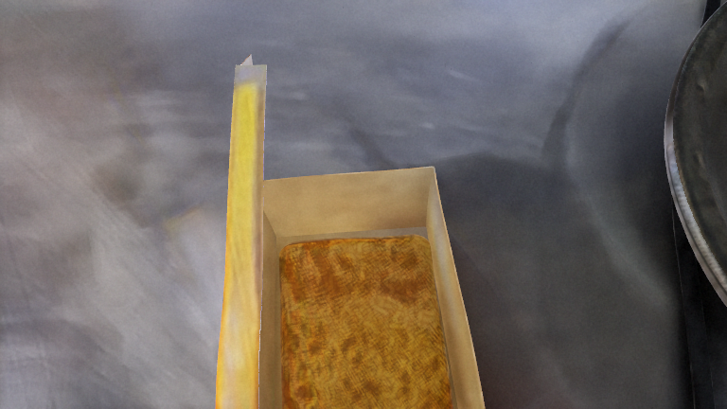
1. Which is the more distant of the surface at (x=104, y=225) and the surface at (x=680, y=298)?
That's the surface at (x=104, y=225).
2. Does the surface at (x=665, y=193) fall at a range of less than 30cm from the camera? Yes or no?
no
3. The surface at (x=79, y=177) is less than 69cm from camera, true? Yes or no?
yes
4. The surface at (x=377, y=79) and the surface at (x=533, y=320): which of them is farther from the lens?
The surface at (x=377, y=79) is further.
